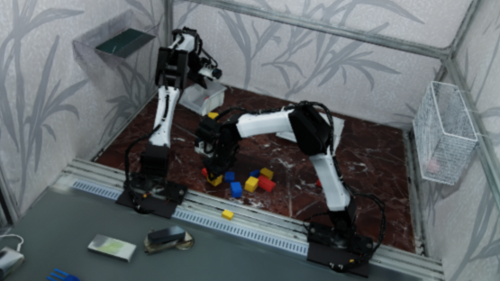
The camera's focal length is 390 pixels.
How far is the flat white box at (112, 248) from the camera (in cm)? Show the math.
True span ≈ 12.4 cm
Edge pixels: (91, 242), (134, 254)
Apparent span = √((134 - 91)² + (254 - 242)²) = 45 px
Depth = focal length · true span / apparent span = 390 · 12.4 / 45 = 107.5 cm
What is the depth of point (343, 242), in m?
1.16
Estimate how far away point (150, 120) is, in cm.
156.6
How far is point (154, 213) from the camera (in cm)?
119.0
